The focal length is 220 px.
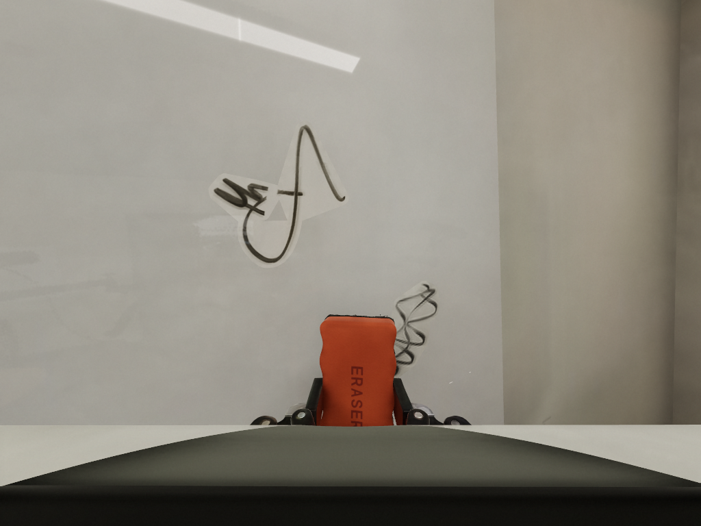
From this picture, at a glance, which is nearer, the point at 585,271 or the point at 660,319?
the point at 585,271

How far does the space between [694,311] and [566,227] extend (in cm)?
93.2

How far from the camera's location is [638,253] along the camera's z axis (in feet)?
2.288

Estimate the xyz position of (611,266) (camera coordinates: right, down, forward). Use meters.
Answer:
(0.721, 0.010, 0.613)

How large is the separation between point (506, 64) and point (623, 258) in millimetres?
671

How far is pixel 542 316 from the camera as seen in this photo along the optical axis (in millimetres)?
469

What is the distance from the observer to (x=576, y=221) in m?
0.520

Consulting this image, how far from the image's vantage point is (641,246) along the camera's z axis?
70.6 cm

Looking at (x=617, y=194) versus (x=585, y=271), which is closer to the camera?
(x=585, y=271)

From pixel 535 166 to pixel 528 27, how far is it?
25.6cm

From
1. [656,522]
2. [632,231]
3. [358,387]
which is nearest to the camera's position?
[656,522]

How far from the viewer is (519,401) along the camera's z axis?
0.442 meters

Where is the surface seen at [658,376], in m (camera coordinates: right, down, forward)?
(1.132, 0.417, 0.817)

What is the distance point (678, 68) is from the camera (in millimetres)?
819

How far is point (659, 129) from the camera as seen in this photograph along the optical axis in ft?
2.461

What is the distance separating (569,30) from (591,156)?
0.276 m

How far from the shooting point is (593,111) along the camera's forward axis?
54.2cm
